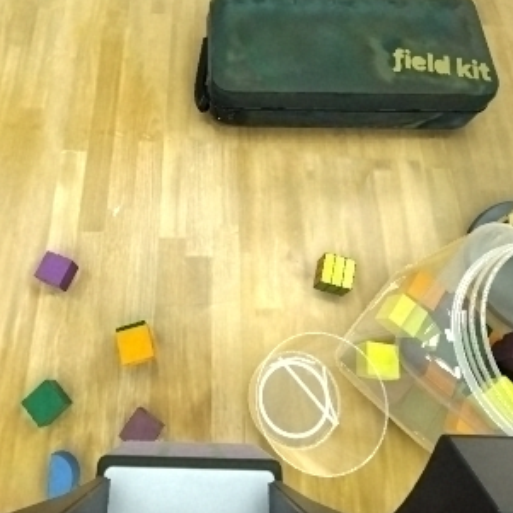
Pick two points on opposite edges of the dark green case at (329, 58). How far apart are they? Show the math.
Actual size ≈ 29.7 cm
Opposite edges: (199, 57), (492, 60)
Size in the image = √((492 − 199)² + (60 − 57)²) = 293 px
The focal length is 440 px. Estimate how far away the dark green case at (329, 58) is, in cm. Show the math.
Distance = focal length × actual size ÷ size in the image = 440 × 29.7 ÷ 293 = 44.6 cm
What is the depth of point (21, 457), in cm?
36.5
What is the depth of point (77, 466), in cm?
35.8
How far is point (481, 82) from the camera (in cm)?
43.8
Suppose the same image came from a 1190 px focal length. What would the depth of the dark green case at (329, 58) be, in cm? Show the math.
Distance = focal length × actual size ÷ size in the image = 1190 × 29.7 ÷ 293 = 120.6 cm
